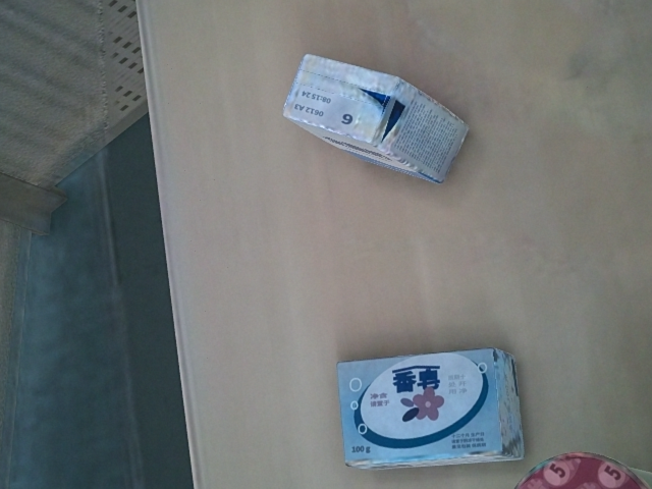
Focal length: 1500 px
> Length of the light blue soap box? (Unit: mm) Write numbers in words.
One hundred four millimetres.
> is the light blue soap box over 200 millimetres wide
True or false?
False.
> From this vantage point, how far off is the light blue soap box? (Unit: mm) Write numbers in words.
Eight hundred thirty-five millimetres.
